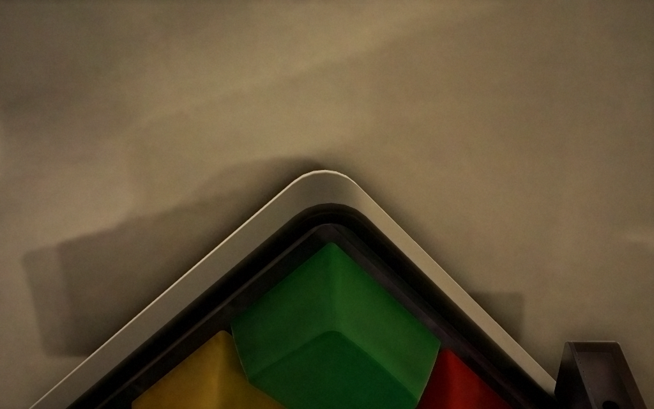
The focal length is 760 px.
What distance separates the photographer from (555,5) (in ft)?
0.314

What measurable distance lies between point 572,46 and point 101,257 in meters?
0.075

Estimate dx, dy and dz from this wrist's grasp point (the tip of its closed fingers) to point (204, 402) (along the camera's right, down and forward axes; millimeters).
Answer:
(-6, 5, -31)

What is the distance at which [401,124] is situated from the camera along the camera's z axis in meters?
0.105

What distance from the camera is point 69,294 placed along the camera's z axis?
12.1 centimetres

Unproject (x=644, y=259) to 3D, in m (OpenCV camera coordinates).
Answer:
(0.049, 0.009, 0.117)

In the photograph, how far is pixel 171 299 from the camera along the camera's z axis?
10.4cm

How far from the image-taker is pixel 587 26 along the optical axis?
0.097 metres

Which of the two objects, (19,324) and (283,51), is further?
(19,324)

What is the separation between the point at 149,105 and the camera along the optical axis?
10.3cm

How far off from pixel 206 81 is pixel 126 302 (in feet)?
0.136

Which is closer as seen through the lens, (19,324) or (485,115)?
(485,115)

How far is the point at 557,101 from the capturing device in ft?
0.337

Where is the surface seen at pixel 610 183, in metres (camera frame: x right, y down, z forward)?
(0.041, -0.003, 0.110)

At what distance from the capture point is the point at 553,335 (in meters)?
0.126

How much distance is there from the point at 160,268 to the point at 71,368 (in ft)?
0.091

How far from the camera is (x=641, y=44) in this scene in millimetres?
98

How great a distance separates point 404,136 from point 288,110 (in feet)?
0.054

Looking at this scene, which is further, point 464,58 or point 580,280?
point 580,280

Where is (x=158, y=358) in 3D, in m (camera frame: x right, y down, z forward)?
(-0.023, 0.021, 0.105)

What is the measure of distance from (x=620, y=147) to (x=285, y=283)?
51mm

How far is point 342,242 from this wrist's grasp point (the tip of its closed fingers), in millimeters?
31

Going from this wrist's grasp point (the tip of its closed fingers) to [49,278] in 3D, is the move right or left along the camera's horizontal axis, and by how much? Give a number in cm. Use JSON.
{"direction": "left", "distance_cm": 3.4}

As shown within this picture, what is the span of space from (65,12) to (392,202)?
51 millimetres
